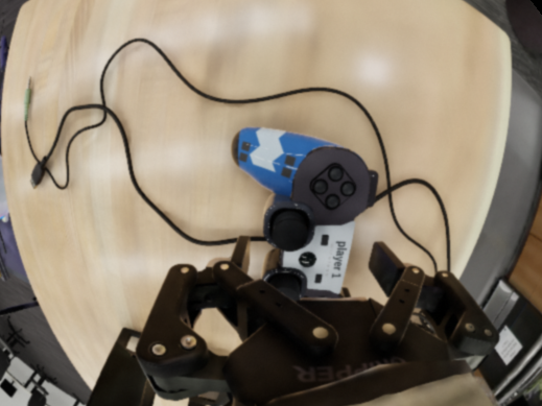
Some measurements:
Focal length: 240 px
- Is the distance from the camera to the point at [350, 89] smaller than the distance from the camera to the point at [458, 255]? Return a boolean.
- true
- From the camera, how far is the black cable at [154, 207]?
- 175 mm
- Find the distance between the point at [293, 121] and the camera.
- 157 mm
